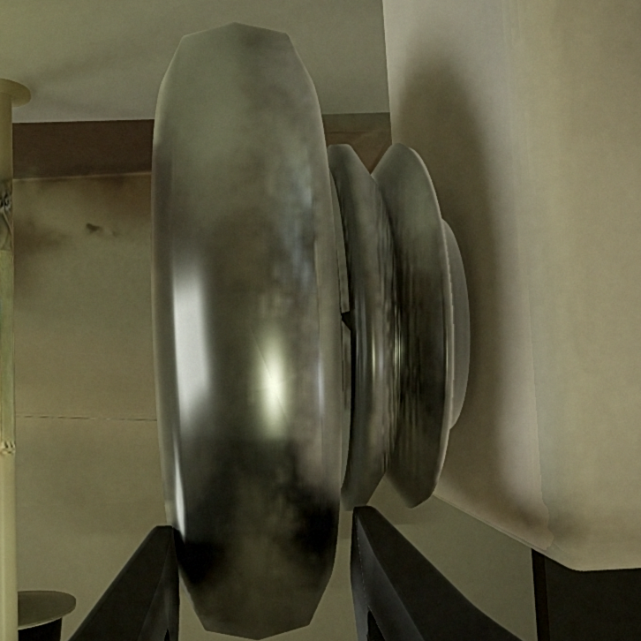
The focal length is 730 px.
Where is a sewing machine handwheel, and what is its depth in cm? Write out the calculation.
Pixel: (343, 363)
Endpoints: (301, 60), (320, 599)
Size in pixels = √((320 - 301)² + (599 - 60)²) = 539 px
Physical size ≈ 8.3 cm
Distance = focal length × physical size / size in pixels = 730 × 8.3 / 539 = 11.2 cm
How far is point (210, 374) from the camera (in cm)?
9.4
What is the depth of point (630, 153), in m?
0.11
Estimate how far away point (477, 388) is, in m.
0.13
